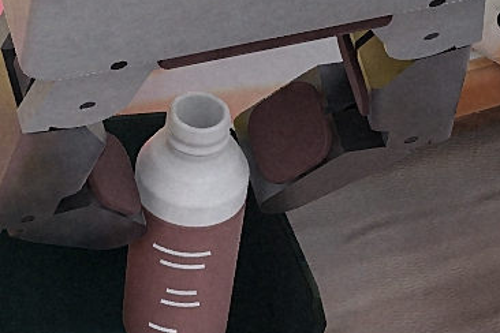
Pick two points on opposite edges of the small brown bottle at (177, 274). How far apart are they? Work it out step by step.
Physical size ~ 3.8 cm
Edges: (127, 267), (233, 283)
Size in pixels = sqrt((233 - 127)**2 + (283 - 267)**2) = 107 px
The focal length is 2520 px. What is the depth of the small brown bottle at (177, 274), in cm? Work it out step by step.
Depth = focal length * physical size / size in pixels = 2520 * 3.8 / 107 = 89.5 cm
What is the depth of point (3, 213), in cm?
80.1
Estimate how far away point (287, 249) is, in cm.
93.3
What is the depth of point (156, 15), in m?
0.688
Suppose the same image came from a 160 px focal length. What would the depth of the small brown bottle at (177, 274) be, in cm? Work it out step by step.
Depth = focal length * physical size / size in pixels = 160 * 3.8 / 107 = 5.7 cm
